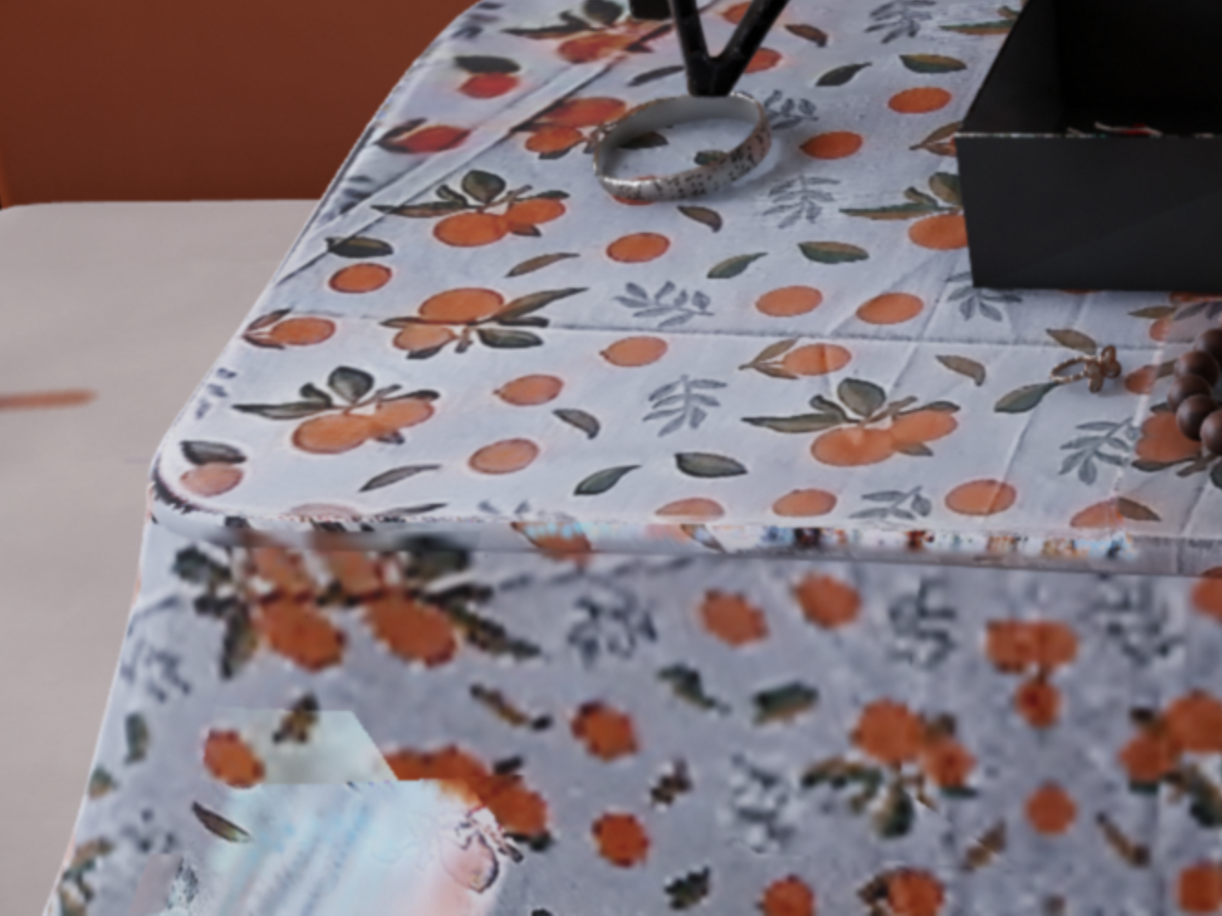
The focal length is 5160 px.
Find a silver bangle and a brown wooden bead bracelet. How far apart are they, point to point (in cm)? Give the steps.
Silver bangle: pixel (649, 189), depth ≈ 180.8 cm
Brown wooden bead bracelet: pixel (1221, 348), depth ≈ 163.3 cm
Difference across the image ≈ 18.8 cm
Depth difference = 180.8 − 163.3 = 17.5 cm
Straight-line distance = √(difference across the image² + depth difference²) = √(18.8² + 17.5²) = 25.7 cm
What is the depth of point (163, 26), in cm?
253.6
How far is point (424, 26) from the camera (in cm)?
249.8
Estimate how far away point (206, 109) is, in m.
2.554
